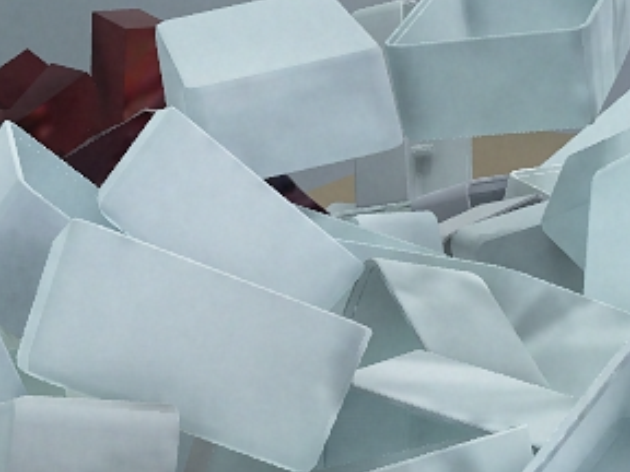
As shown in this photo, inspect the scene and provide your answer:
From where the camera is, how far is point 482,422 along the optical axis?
35.9 centimetres

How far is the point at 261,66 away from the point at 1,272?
12.5 centimetres

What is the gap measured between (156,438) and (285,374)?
0.026m

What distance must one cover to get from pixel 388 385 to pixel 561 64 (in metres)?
0.192

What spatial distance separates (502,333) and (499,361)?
12 millimetres

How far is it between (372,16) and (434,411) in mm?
535

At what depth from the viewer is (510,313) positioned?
0.478m

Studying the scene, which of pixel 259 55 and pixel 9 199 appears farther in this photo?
pixel 259 55

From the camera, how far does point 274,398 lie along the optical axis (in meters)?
0.357

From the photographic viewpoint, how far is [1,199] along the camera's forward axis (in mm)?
443

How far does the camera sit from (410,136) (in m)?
0.565

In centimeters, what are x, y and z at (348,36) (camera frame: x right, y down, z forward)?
(0.9, -5.2, 55.7)

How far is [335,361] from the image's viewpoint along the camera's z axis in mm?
359

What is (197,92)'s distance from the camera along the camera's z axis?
538mm

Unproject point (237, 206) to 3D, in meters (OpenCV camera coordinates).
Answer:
(-0.016, -0.006, 0.451)

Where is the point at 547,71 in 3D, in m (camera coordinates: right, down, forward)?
(0.059, -0.042, 0.547)

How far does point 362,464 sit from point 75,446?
54 mm

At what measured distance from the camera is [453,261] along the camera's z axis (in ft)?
1.614

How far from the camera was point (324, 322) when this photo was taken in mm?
358
